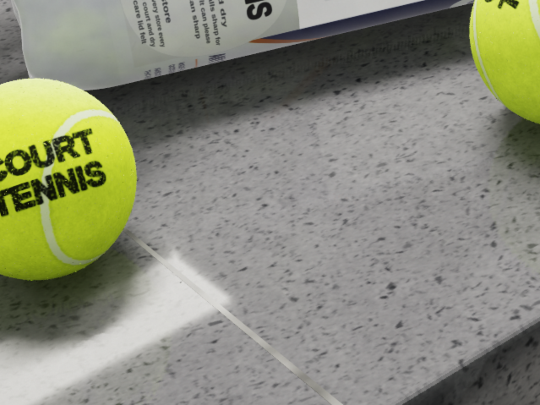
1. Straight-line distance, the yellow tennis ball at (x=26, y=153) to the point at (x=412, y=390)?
Estimated: 5.7 in.
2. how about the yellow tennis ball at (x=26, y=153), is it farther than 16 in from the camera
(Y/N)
Y
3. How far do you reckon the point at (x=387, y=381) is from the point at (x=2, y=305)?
Roughly 5.6 in.
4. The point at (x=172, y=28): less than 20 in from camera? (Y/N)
N
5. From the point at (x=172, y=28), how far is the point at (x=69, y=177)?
They're about 4.8 in apart.
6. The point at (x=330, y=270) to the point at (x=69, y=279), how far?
Somewhere around 3.5 in.
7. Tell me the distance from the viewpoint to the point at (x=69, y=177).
Roughly 27.8 in from the viewpoint.
